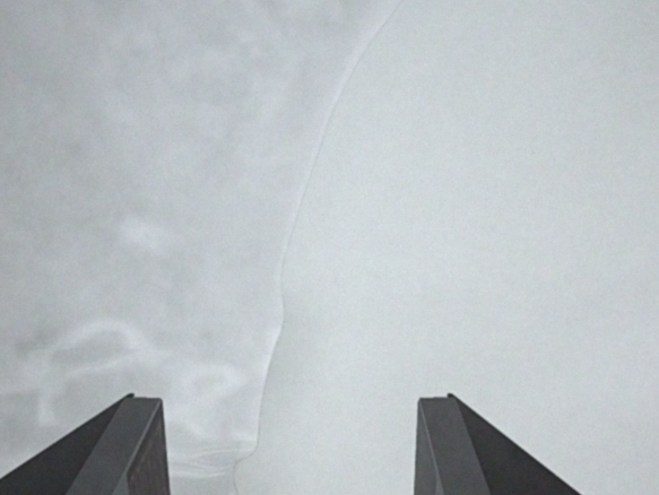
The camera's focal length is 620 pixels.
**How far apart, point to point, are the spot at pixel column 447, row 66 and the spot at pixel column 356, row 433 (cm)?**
Around 12.7 centimeters.

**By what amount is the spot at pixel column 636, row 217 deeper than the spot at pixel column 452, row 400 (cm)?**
11.9 centimeters.

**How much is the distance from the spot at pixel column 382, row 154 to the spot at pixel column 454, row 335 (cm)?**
approx 7.7 centimeters

